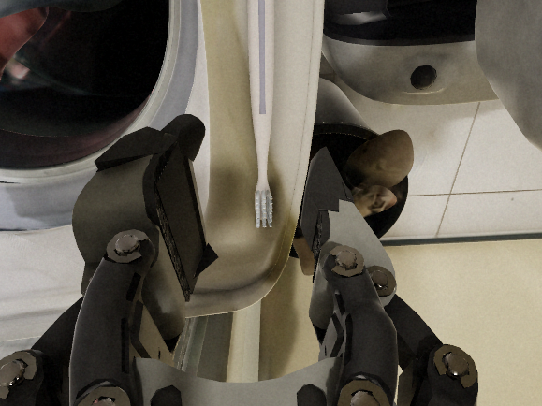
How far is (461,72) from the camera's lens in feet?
2.253

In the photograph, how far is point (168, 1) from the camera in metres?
0.508

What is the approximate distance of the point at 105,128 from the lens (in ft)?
1.320

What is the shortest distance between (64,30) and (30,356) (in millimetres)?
578

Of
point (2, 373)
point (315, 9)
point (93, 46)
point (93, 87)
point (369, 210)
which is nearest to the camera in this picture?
point (2, 373)

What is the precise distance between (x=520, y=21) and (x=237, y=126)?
17.8 cm

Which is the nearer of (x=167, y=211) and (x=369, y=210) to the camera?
(x=167, y=211)

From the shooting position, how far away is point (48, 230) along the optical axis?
33.8cm

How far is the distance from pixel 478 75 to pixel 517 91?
1.883 ft

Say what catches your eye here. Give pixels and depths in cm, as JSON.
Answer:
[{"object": "white toothbrush", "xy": [260, 123], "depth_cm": 21.1}, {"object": "brown cloth", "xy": [370, 160], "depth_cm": 68.9}]

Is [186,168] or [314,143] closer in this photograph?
[186,168]

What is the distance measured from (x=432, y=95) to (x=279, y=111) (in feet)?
2.105

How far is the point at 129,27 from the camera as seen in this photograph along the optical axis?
52.7 cm

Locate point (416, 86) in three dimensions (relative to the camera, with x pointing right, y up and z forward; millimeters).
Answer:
(286, 229, 687)

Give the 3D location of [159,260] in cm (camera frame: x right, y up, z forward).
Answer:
(-2.6, -1.4, 8.3)

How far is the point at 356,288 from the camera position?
0.077 metres

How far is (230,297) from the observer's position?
1.015 feet

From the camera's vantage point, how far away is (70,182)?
1.162 ft
